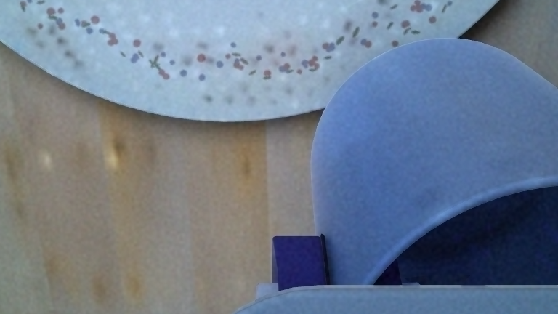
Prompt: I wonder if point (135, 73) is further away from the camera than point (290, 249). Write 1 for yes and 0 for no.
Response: 1

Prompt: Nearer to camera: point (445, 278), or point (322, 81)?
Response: Point (445, 278).

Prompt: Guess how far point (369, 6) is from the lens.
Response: 9.9 inches.

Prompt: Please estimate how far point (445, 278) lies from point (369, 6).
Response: 4.1 inches.

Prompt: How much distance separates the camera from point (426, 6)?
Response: 9.8 inches.

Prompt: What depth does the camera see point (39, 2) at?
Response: 9.9 inches.

